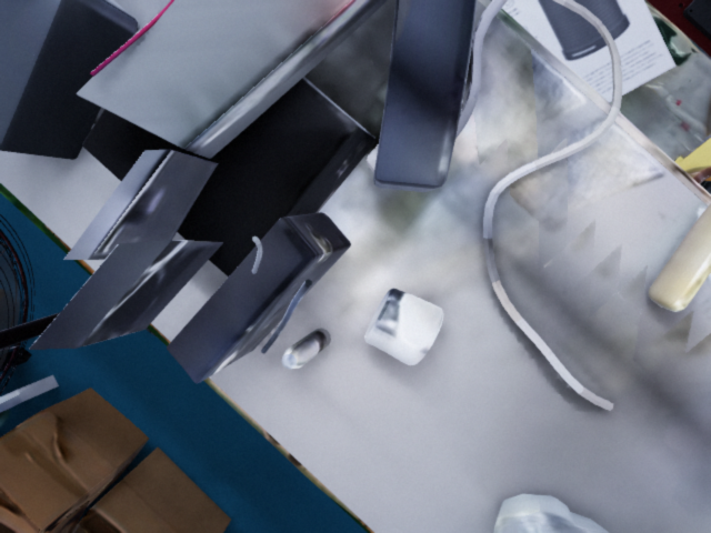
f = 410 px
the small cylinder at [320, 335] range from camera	35.2cm.
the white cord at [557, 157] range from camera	30.9cm.
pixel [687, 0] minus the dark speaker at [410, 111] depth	71.5cm.
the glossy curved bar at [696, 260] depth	29.3cm.
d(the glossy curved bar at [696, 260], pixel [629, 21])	48.1cm.
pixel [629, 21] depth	59.0cm.
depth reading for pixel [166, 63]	25.1cm.
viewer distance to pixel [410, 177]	27.5cm.
